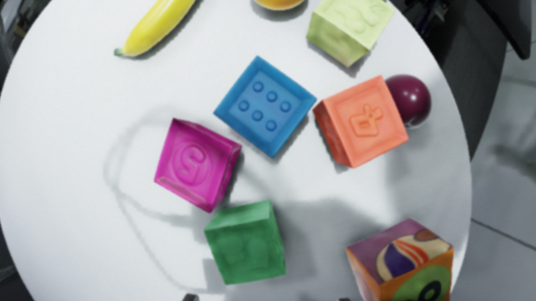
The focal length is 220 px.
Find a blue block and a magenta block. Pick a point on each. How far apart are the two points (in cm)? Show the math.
Blue block: at (267, 120), depth ≈ 16.0 cm
Magenta block: at (192, 167), depth ≈ 16.0 cm
Offset across the image ≈ 6.6 cm
Depth offset = 16.0 − 16.0 = 0.0 cm
Distance = √(offset across the image² + depth offset²) = √(6.6² + 0.0²) = 6.6 cm
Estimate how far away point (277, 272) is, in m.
0.163
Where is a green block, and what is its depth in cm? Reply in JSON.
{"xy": [234, 240], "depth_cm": 16.2}
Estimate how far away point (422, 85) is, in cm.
15.9
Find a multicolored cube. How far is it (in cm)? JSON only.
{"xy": [401, 275], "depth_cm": 13.8}
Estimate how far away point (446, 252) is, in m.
0.137
